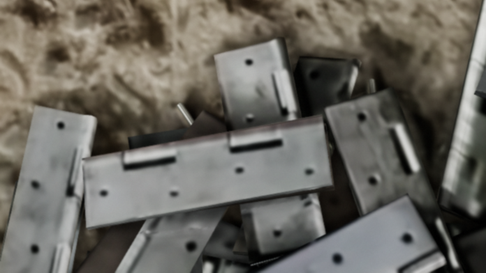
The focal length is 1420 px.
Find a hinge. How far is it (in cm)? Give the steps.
Pixel: (177, 186)
Opposite edges: (84, 194), (327, 150)
Apparent size = sqrt((327 - 84)^2 + (194 - 150)^2) = 247 px
Physical size: about 12.2 cm
Depth = focal length * physical size / apparent size = 1420 * 12.2 / 247 = 70.1 cm
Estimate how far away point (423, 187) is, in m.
0.70
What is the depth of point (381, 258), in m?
0.67
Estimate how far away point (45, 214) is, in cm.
71.2
